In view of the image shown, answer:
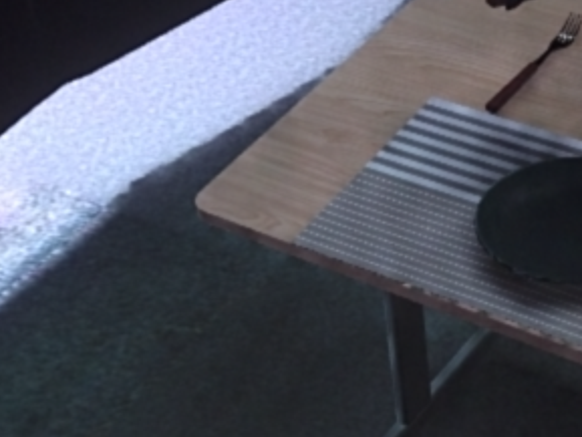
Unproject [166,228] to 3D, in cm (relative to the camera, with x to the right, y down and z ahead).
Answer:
(-20.7, 1.7, 305.3)

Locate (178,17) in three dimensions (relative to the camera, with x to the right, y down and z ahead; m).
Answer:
(-0.196, -0.350, 3.208)

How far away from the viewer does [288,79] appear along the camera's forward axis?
10.993 ft

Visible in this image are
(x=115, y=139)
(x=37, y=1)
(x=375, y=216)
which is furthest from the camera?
(x=115, y=139)

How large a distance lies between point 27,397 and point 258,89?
0.829 metres

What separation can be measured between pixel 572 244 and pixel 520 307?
10.4 cm

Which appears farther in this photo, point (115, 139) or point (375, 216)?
point (115, 139)

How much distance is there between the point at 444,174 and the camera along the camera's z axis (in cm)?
208.3

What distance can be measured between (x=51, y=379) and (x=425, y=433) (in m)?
0.588

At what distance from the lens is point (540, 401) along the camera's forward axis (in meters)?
2.638

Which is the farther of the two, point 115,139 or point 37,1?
point 115,139

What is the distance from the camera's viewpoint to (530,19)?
2.309 metres

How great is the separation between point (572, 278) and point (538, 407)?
0.757 meters

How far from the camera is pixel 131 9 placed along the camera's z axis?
313.5 centimetres

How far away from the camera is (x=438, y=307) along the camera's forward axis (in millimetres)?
1934

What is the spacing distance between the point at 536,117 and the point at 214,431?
30.76 inches

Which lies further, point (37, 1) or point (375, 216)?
point (37, 1)

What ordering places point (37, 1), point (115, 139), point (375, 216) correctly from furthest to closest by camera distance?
point (115, 139)
point (37, 1)
point (375, 216)

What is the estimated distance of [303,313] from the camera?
9.343 ft

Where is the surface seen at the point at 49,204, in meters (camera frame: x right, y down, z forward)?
(-0.412, -0.024, 3.144)

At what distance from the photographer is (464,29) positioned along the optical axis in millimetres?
2310

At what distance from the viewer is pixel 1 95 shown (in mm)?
2992

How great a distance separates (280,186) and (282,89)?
1237mm
